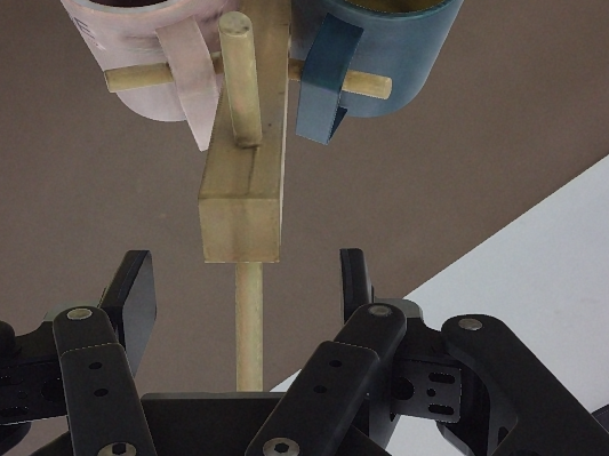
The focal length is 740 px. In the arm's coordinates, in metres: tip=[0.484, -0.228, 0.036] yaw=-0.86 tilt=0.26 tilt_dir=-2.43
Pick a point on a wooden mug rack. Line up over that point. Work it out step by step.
Wooden mug rack: pixel (251, 94)
Going straight down, the gripper lands at: (252, 239)
Gap right in the picture ≈ 0.000 m
Gap up in the picture ≈ 0.038 m
Picture right, in the arm's axes = (cos(yaw), sin(yaw)) = (cos(-0.86), sin(-0.86)) = (0.652, -0.758)
Picture up, in the arm's axes = (-sin(yaw), cos(yaw)) = (0.758, 0.652)
Move = gap right · picture right + gap up · picture up = 0.000 · (0.652, -0.758) + 0.038 · (0.758, 0.652) = (0.029, 0.025) m
New position = tip + move = (0.484, -0.228) + (0.029, 0.025) = (0.513, -0.203) m
Distance to move = √(0.029² + 0.025²) = 0.038 m
Already lined up (within 0.02 m)? 0.038 ≥ 0.02, so no
